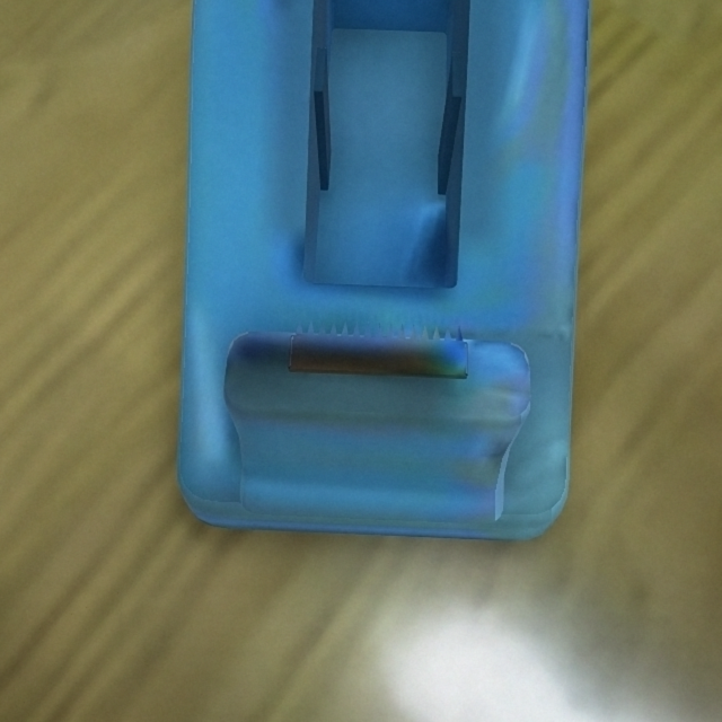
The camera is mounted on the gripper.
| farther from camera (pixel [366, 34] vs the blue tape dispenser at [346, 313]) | pixel [366, 34] |
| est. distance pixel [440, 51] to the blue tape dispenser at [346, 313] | 64mm |
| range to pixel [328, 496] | 110mm |
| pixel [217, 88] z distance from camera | 114mm |
